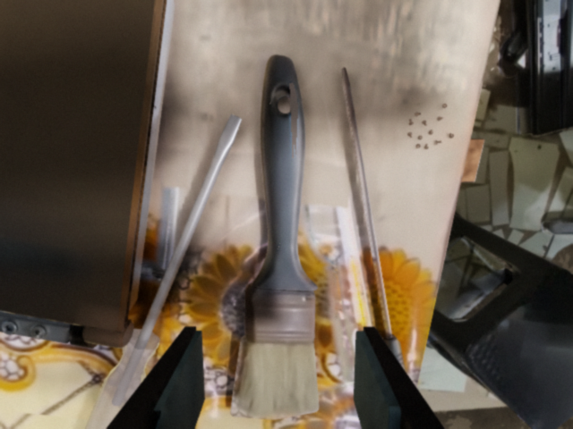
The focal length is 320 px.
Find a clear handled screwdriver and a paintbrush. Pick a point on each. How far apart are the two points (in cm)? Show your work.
Clear handled screwdriver: pixel (131, 378), depth ≈ 17.5 cm
Paintbrush: pixel (264, 386), depth ≈ 18.5 cm
Difference across the image ≈ 7.4 cm
Depth difference = 18.5 - 17.5 = 1.0 cm
Distance = √(difference across the image² + depth difference²) = √(7.4² + 1.0²) = 7.5 cm
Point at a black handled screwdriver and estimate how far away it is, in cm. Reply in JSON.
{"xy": [394, 348], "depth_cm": 18.0}
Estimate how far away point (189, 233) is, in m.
0.166
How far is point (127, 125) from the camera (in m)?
0.140
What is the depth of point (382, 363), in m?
0.095
